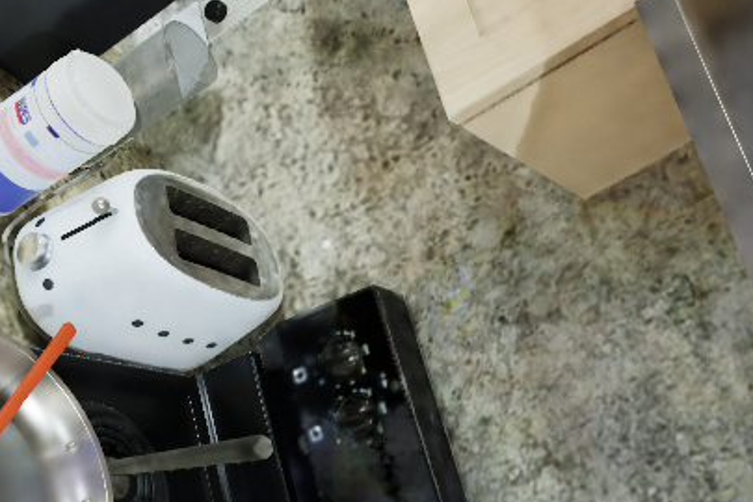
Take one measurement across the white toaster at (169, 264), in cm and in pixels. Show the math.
Real span ≈ 29.5 cm
Endpoints: (37, 331), (257, 221)
Span in the image = √((257 - 37)² + (331 - 221)²) = 246 px
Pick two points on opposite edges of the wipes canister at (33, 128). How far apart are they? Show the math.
Real span ≈ 10.3 cm
Endpoints: (11, 95), (65, 174)
Span in the image = √((65 - 11)² + (174 - 95)²) = 96 px
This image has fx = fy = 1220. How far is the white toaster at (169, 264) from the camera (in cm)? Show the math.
Depth = focal length × real span / span in the image = 1220 × 29.5 / 246 = 146.3 cm
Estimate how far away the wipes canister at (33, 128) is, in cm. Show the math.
Depth = focal length × real span / span in the image = 1220 × 10.3 / 96 = 130.9 cm
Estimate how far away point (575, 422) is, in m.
1.316
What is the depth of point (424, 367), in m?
1.421
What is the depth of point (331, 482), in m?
1.348
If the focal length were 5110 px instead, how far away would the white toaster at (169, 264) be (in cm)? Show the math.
Depth = focal length × real span / span in the image = 5110 × 29.5 / 246 = 612.8 cm
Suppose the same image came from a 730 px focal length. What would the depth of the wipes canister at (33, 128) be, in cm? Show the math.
Depth = focal length × real span / span in the image = 730 × 10.3 / 96 = 78.3 cm
